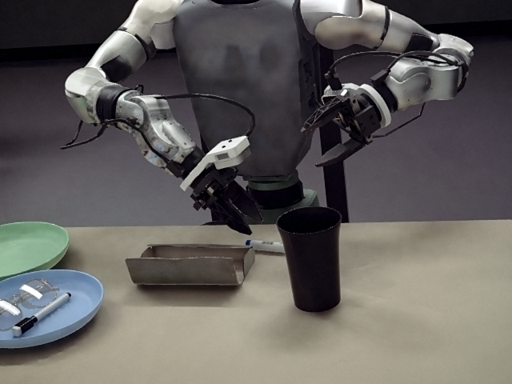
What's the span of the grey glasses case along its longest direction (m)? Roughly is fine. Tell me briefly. About 0.2 m.
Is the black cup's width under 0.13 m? Yes.
